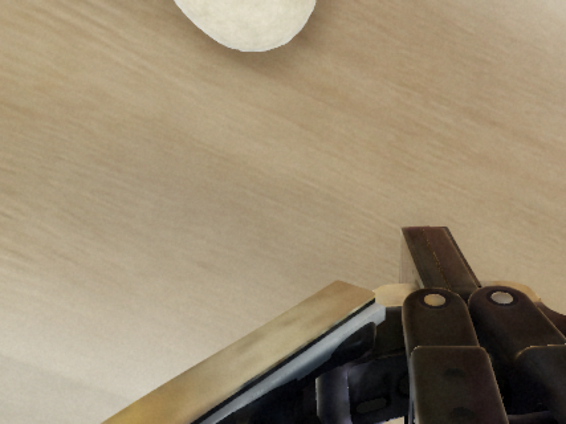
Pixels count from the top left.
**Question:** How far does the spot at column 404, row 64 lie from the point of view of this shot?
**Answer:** About 184 millimetres.

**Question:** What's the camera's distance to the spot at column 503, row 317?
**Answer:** About 115 millimetres.

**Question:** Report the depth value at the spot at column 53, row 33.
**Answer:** About 181 millimetres.

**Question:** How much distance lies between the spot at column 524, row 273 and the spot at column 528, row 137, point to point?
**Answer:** About 47 millimetres.

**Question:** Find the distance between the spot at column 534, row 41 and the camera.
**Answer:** About 181 millimetres.

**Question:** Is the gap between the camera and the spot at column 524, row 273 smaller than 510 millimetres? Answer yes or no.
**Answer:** Yes.

